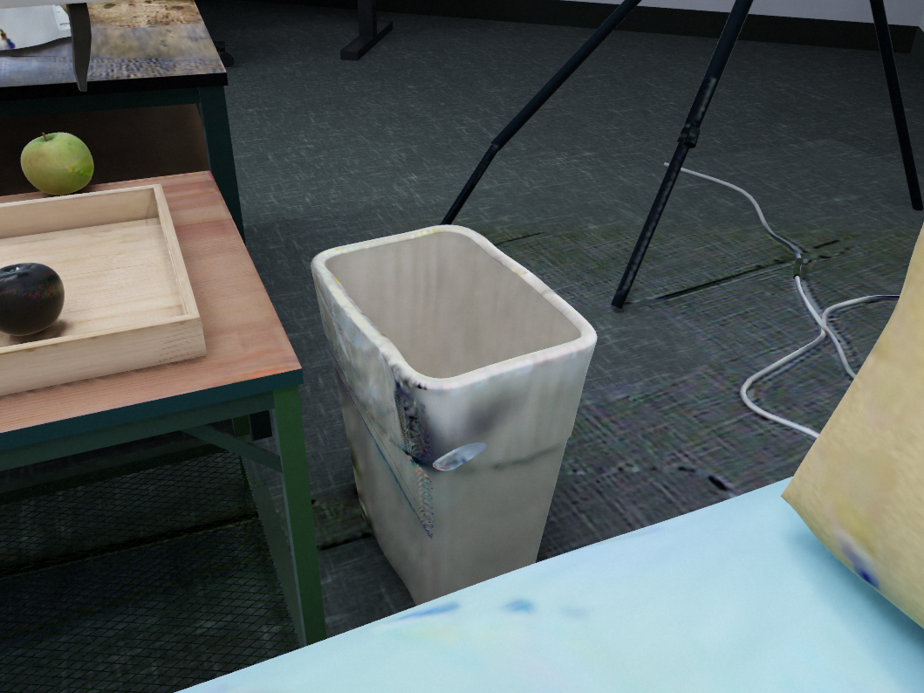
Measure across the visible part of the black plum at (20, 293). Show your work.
True size ≈ 5.7 cm
Opposite edges: (20, 263), (20, 336)
Size in pixels = 336 - 263 = 73 px
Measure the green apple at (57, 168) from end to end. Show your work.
True size ≈ 6.7 cm
Opposite edges: (57, 132), (57, 195)
Size in pixels = 195 - 132 = 63 px
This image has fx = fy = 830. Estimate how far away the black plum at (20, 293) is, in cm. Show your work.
Depth = focal length * true size / size in pixels = 830 * 5.7 / 73 = 64.8 cm
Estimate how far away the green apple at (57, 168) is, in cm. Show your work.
Depth = focal length * true size / size in pixels = 830 * 6.7 / 63 = 88.3 cm
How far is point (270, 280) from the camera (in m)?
1.77
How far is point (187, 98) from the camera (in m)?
1.03
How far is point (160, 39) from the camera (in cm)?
113.6
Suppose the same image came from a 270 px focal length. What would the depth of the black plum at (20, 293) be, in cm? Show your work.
Depth = focal length * true size / size in pixels = 270 * 5.7 / 73 = 21.1 cm
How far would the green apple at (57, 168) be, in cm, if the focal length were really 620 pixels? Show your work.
Depth = focal length * true size / size in pixels = 620 * 6.7 / 63 = 65.9 cm
